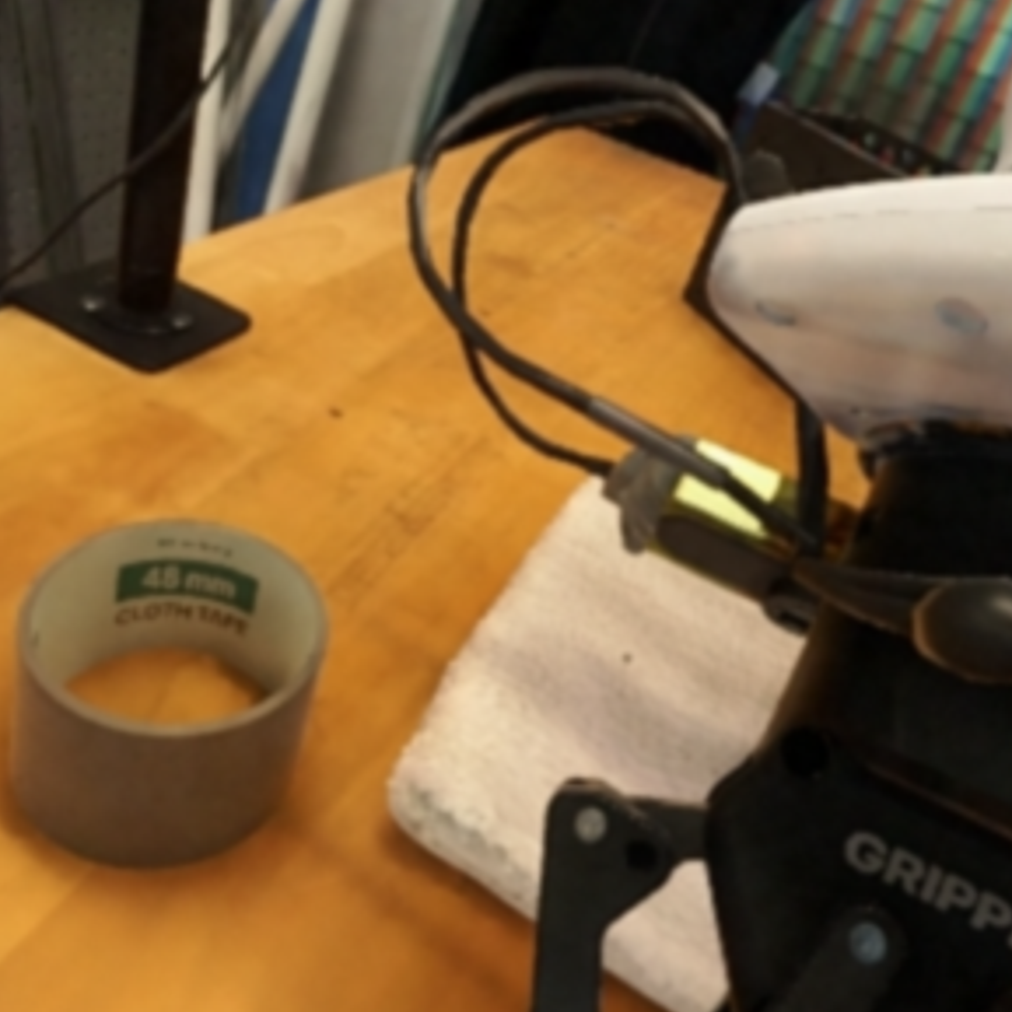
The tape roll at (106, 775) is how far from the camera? The tape roll at (106, 775) appears at a camera distance of 9.4in.
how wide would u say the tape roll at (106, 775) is The physical width of the tape roll at (106, 775) comes out to 2.8in.
